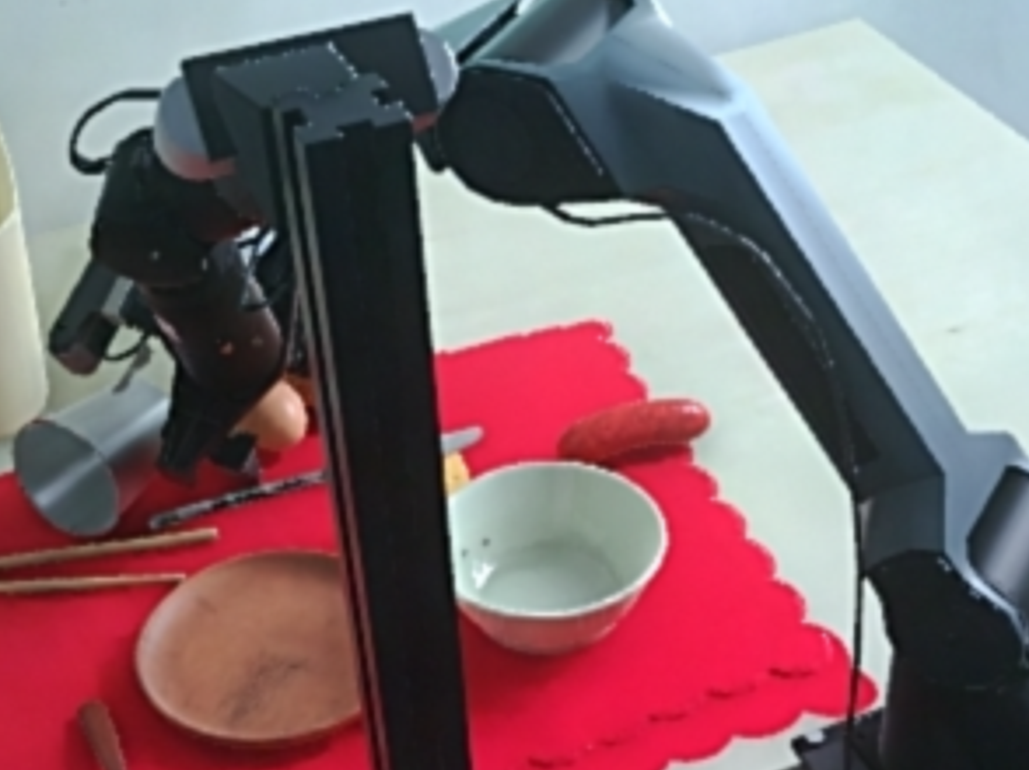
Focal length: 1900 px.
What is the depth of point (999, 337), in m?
1.232
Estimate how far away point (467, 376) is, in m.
1.224
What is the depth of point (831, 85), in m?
1.493
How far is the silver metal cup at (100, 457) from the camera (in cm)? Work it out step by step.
Actual span ≈ 7.0 cm
Opposite edges: (76, 403), (125, 510)
Span in pixels = √((125 - 76)² + (510 - 403)²) = 118 px
Depth = focal length · actual span / span in pixels = 1900 · 7.0 / 118 = 112.7 cm
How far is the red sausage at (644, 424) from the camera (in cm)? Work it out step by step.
Actual span ≈ 9.6 cm
Opposite edges: (556, 445), (710, 410)
Span in pixels = √((710 - 556)² + (445 - 410)²) = 158 px
Depth = focal length · actual span / span in pixels = 1900 · 9.6 / 158 = 115.4 cm
